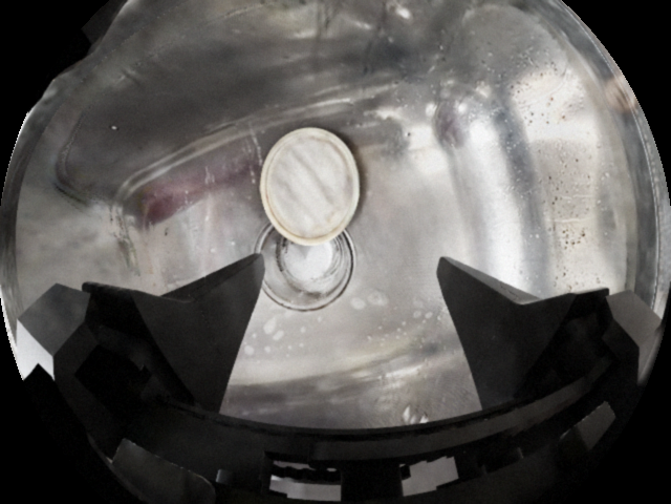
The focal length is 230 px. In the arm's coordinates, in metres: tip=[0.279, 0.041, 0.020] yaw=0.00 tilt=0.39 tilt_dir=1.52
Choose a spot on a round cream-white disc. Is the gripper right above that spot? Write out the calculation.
Round cream-white disc: pixel (320, 209)
Going straight down, the gripper lands at: (343, 250)
Error right in the image ≈ -0.021 m
Error up in the image ≈ 0.036 m
Image right, in the arm's axes = (cos(yaw), sin(yaw)) = (cos(0.00), sin(0.00)) = (1.000, 0.000)
Image up, in the arm's axes = (-sin(yaw), cos(yaw)) = (0.000, 1.000)
Move = error right * image right + error up * image up = -0.021 * (1.000, 0.000) + 0.036 * (0.000, 1.000) = (-0.021, 0.036) m
Target = tip + move = (0.279, 0.041) + (-0.021, 0.036) = (0.258, 0.077) m
Distance to move = sqrt((-0.021)^2 + 0.036^2) = 0.042 m
Lined up (within 0.02 m)? 0.042 >= 0.02, so no
